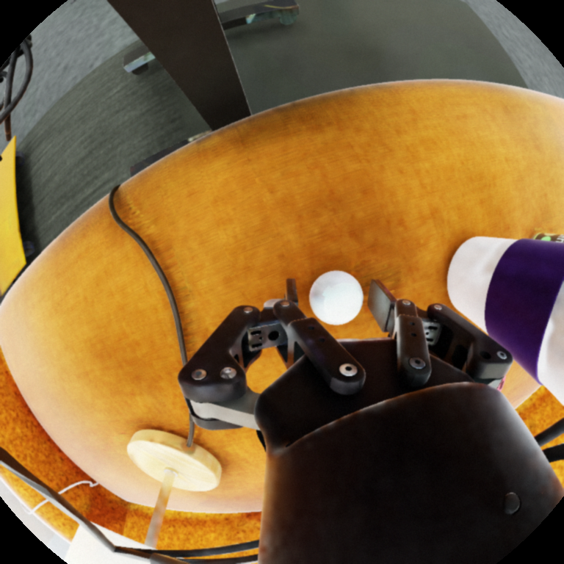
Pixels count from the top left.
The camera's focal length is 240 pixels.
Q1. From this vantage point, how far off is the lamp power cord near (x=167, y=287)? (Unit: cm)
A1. 18 cm

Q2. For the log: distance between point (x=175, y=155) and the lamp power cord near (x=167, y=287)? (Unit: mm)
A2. 133 mm

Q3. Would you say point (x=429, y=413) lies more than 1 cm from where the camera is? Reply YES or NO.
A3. YES

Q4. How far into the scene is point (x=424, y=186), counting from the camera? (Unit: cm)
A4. 17 cm

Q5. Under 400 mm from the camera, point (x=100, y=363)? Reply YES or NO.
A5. YES

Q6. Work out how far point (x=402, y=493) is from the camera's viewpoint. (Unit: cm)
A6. 2 cm

